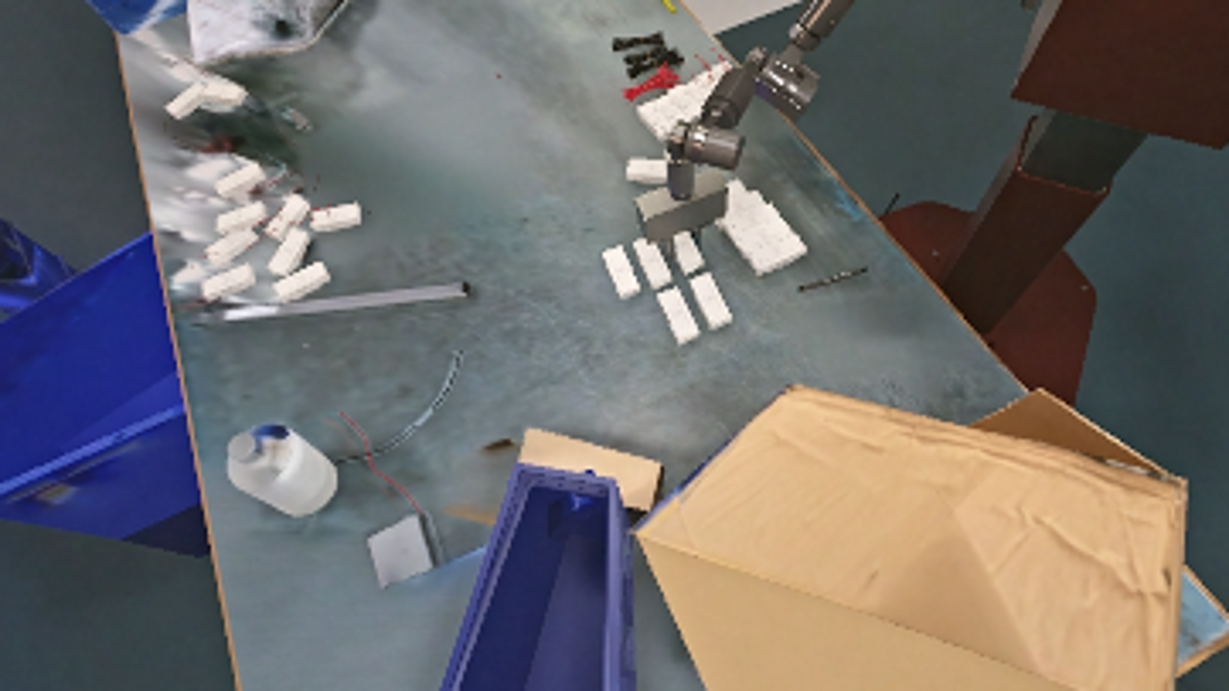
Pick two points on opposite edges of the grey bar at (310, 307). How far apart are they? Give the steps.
True size: about 49.7 cm
Endpoints: (215, 318), (469, 290)
Size in pixels = sqrt((469 - 215)^2 + (318 - 290)^2) = 256 px
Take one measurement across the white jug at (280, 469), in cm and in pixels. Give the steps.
True size: about 10.3 cm
Endpoints: (265, 500), (297, 436)
Size in pixels = sqrt((297 - 265)^2 + (500 - 436)^2) = 72 px
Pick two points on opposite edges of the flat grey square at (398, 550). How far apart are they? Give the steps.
True size: about 9.9 cm
Endpoints: (374, 560), (435, 537)
Size in pixels = sqrt((435 - 374)^2 + (560 - 537)^2) = 65 px
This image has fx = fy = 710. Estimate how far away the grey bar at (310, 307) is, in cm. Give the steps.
Depth = focal length * true size / size in pixels = 710 * 49.7 / 256 = 137.8 cm
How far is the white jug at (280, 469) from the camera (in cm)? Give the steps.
Depth = focal length * true size / size in pixels = 710 * 10.3 / 72 = 101.6 cm
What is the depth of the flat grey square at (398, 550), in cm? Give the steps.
Depth = focal length * true size / size in pixels = 710 * 9.9 / 65 = 108.1 cm
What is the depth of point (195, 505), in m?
1.650
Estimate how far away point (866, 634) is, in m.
0.714
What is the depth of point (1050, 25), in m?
0.903
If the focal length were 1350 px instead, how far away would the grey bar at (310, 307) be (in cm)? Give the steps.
Depth = focal length * true size / size in pixels = 1350 * 49.7 / 256 = 262.1 cm
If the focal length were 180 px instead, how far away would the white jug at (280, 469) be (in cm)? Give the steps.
Depth = focal length * true size / size in pixels = 180 * 10.3 / 72 = 25.8 cm
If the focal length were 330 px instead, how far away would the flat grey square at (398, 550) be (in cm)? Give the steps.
Depth = focal length * true size / size in pixels = 330 * 9.9 / 65 = 50.3 cm
